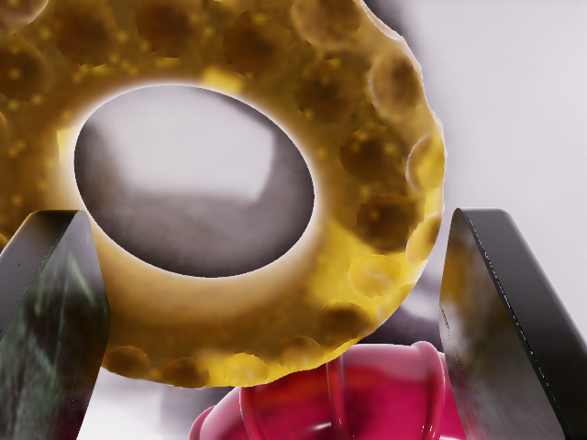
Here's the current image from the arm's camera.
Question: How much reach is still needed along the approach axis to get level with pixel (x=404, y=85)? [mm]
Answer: 15mm

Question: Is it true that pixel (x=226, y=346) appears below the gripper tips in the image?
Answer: yes

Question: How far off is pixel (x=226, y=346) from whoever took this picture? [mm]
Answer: 108mm

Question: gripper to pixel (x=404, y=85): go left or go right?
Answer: right

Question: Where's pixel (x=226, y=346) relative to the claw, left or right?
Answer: left

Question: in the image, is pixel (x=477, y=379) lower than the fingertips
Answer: yes

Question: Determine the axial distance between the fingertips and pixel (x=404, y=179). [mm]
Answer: 9mm

